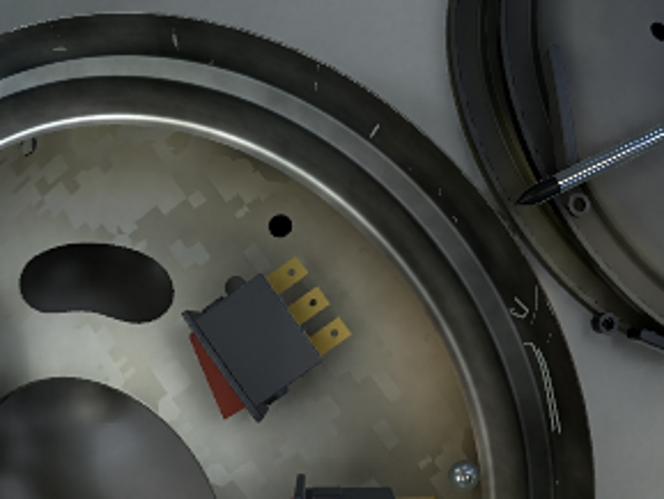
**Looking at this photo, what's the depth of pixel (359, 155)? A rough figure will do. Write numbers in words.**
Eleven centimetres.

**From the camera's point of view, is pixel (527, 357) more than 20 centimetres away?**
No.

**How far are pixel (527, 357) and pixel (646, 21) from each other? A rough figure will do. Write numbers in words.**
Fourteen centimetres.

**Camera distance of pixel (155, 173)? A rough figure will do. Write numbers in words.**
Thirteen centimetres.

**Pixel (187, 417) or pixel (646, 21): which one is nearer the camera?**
Pixel (187, 417).

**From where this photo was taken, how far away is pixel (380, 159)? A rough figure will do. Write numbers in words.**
Eleven centimetres.

